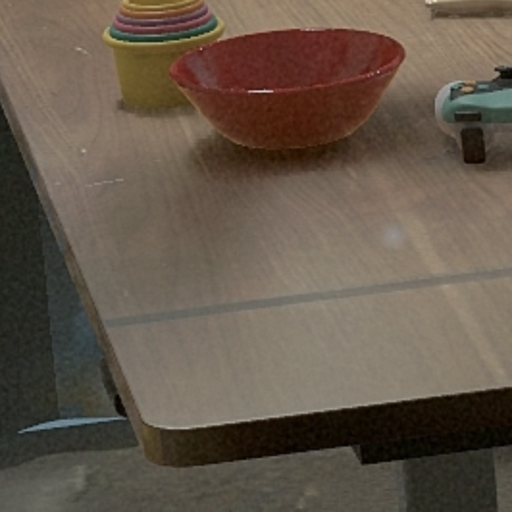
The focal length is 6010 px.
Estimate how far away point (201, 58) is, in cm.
419.5
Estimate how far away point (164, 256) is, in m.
3.912
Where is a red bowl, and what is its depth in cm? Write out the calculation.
Pixel: (262, 106)
Edges: (180, 89), (386, 89)
Span in the image = 386 - 180 = 206 px
Physical span: about 14.1 cm
Depth = focal length * physical span / span in the image = 6010 * 14.1 / 206 = 411.4 cm
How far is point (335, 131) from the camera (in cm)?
411.7
